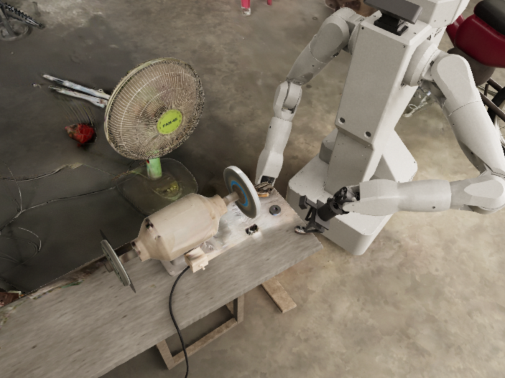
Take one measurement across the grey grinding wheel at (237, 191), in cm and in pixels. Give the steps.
Actual size ≈ 20.5 cm
Opposite edges: (225, 167), (250, 217)
Size in the image = √((250 - 225)² + (217 - 167)²) = 56 px
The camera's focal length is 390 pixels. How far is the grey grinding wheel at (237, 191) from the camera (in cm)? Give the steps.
Distance from the camera = focal length × actual size / size in the image = 390 × 20.5 / 56 = 142.8 cm
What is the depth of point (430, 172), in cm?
246.0
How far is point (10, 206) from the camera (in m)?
2.036
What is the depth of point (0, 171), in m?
2.170
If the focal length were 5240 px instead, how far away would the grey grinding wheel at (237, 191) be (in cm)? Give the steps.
Distance from the camera = focal length × actual size / size in the image = 5240 × 20.5 / 56 = 1918.2 cm
